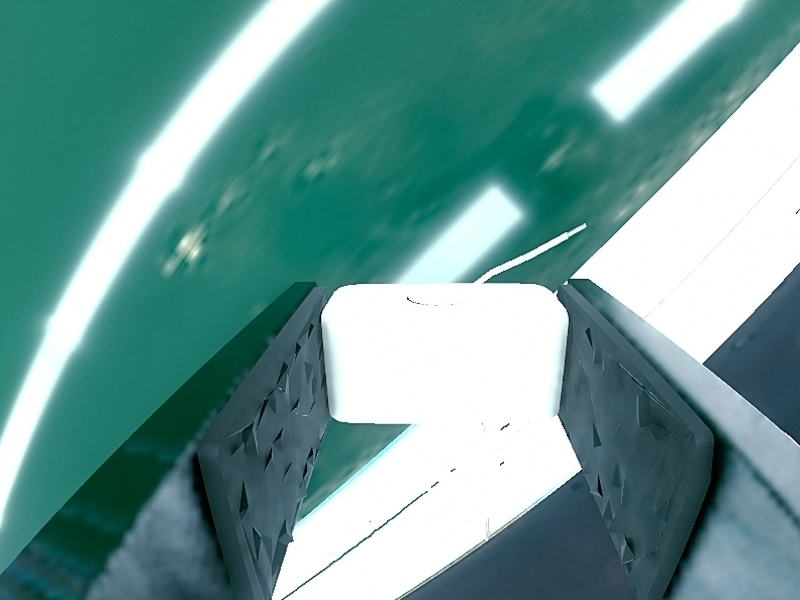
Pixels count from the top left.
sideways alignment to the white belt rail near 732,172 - Right by 7cm.
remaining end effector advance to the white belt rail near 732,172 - 3cm.
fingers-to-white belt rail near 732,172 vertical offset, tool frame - Up by 3cm.
